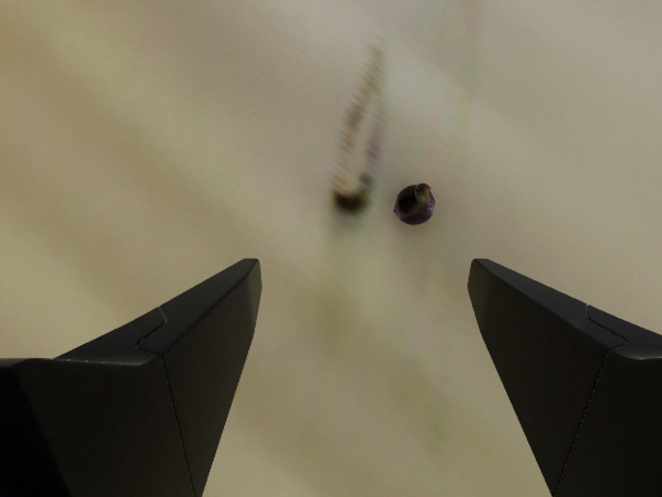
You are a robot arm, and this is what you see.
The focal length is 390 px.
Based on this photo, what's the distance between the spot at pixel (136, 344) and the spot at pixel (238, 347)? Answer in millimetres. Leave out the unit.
31

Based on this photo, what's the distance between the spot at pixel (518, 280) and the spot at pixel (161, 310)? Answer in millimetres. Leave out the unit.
78

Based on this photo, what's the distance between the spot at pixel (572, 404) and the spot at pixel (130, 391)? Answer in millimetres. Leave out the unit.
72

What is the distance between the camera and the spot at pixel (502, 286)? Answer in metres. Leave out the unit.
0.090

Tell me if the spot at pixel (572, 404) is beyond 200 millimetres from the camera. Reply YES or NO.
NO

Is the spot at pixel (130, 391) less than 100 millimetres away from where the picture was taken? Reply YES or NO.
YES

